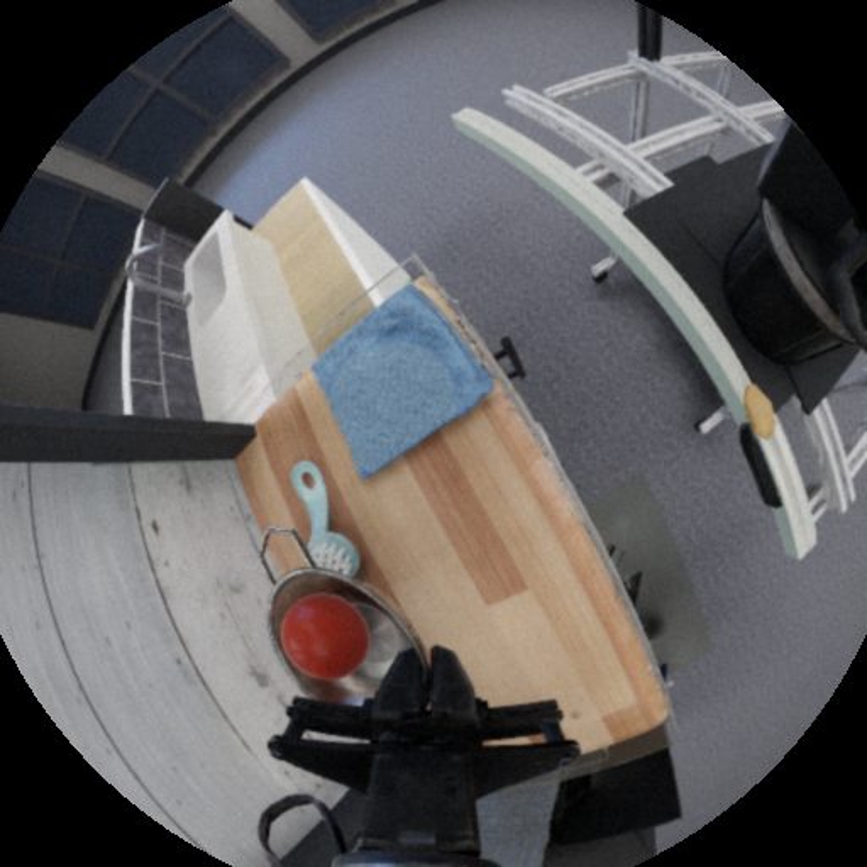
Q1. Which is nearer the fingertip pads, the light blue brush @ 322,542 or the blue cloth @ 385,353?
A1. light blue brush

